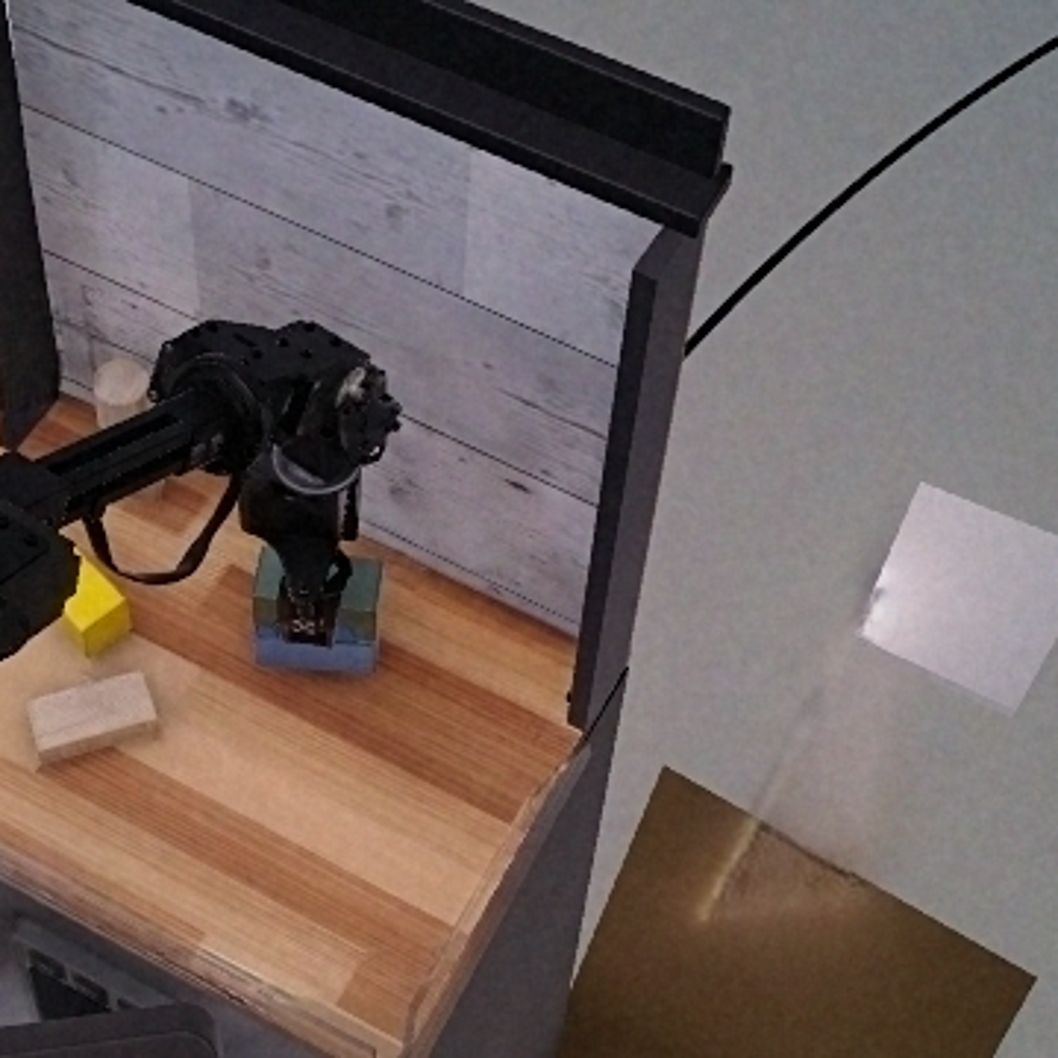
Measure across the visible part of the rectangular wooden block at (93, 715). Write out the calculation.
Actual size ≈ 6.0 cm
Endpoints: (32, 733), (152, 699)
Size in the image = √((152 − 32)² + (733 − 699)²) = 125 px
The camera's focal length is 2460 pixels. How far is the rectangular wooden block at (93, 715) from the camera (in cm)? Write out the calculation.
Distance from the camera = focal length × actual size / size in the image = 2460 × 6.0 / 125 = 118.1 cm
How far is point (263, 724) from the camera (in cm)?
120.8
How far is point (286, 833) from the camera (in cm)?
117.6
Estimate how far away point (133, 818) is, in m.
1.183
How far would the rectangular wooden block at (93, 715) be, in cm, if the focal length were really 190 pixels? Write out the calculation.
Distance from the camera = focal length × actual size / size in the image = 190 × 6.0 / 125 = 9.1 cm
